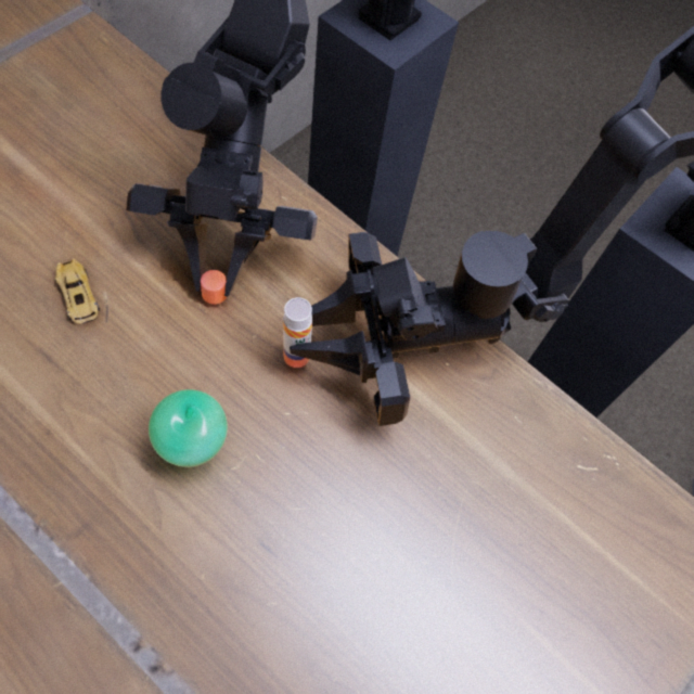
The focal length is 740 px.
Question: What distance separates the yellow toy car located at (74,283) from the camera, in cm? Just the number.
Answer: 77.0

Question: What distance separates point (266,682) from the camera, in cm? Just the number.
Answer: 62.7

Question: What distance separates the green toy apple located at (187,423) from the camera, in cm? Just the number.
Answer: 65.3

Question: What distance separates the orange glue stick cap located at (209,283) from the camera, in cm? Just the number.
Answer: 76.4

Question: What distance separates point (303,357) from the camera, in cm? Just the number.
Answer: 71.0

